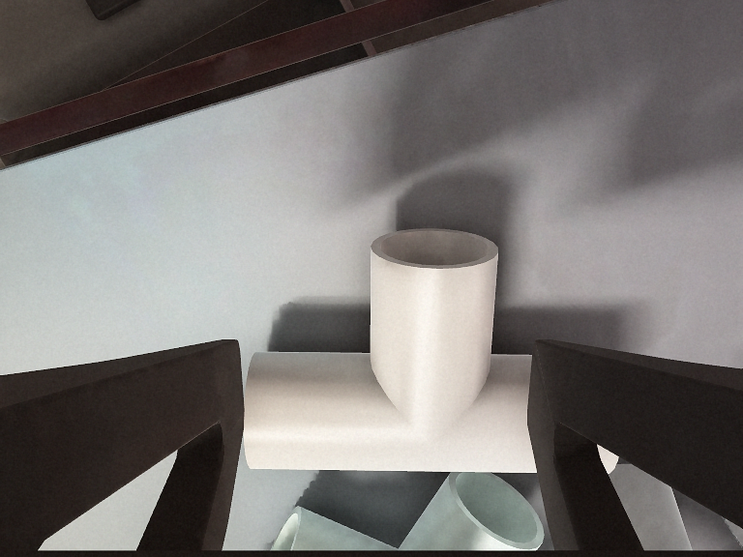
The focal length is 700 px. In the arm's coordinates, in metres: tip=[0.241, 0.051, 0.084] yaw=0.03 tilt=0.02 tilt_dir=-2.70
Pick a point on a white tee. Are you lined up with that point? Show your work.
White tee: pixel (387, 400)
Spot straight below the gripper: (385, 315)
Offset right in the picture ≈ 0.000 m
Offset up in the picture ≈ -0.017 m
Picture right, in the arm's axes = (cos(yaw), sin(yaw)) = (cos(0.03), sin(0.03)) = (1.000, 0.030)
Picture up, in the arm's axes = (-sin(yaw), cos(yaw)) = (-0.030, 1.000)
Move = offset right * picture right + offset up * picture up = 0.000 * (1.000, 0.030) + (-0.017) * (-0.030, 1.000) = (0.001, -0.017) m
New position = tip + move = (0.241, 0.051) + (0.001, -0.017) = (0.242, 0.034) m
Length of the move = sqrt(0.001^2 + (-0.017)^2) = 0.017 m
Lined up (within 0.02 m)? 0.017 < 0.02, so yes
